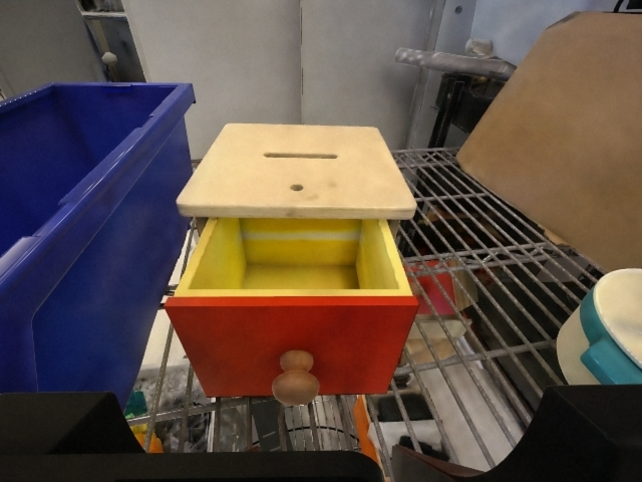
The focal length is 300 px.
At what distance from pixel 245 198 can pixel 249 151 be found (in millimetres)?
74

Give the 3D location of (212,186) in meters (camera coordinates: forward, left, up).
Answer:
(0.196, 0.072, 0.036)

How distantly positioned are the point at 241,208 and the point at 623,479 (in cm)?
17.5

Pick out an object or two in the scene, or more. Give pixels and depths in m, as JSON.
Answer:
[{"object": "wooden box", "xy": [276, 318], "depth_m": 0.141}]

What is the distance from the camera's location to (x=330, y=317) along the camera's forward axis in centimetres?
14.2

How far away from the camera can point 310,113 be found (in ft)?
3.505

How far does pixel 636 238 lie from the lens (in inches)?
11.50

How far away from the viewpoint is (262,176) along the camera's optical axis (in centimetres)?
20.9

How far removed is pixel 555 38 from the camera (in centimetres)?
39.1

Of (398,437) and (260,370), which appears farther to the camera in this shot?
(398,437)

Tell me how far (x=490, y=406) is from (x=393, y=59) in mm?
1095

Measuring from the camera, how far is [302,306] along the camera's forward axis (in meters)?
0.136

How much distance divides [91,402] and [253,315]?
9.6cm

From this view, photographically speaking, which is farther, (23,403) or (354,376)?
(354,376)

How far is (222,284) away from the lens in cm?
19.9

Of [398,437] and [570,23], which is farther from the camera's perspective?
[398,437]

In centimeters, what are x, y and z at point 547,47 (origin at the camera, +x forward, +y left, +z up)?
(39.8, -30.2, 25.8)

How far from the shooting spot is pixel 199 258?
159 millimetres
